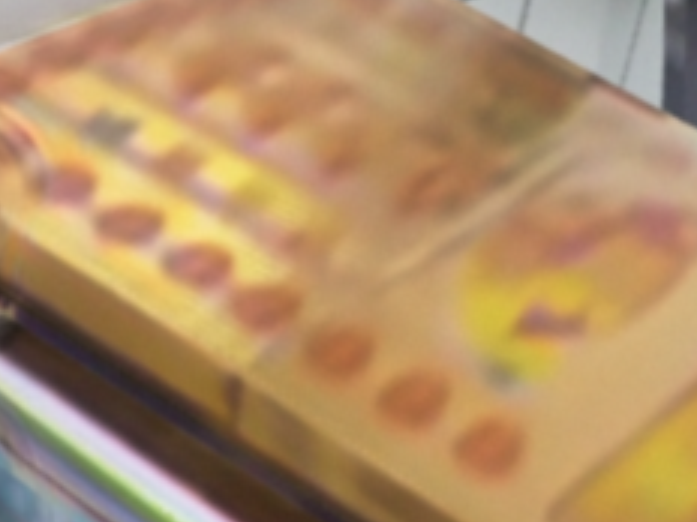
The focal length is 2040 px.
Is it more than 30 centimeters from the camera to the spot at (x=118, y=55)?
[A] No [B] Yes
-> [B] Yes
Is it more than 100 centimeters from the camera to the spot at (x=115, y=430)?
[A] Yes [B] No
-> [B] No
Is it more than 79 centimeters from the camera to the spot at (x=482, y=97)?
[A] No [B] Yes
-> [A] No
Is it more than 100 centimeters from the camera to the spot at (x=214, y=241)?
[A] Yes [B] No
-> [B] No
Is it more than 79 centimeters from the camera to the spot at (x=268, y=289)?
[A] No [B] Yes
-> [A] No
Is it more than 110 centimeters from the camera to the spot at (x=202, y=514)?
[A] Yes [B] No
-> [B] No
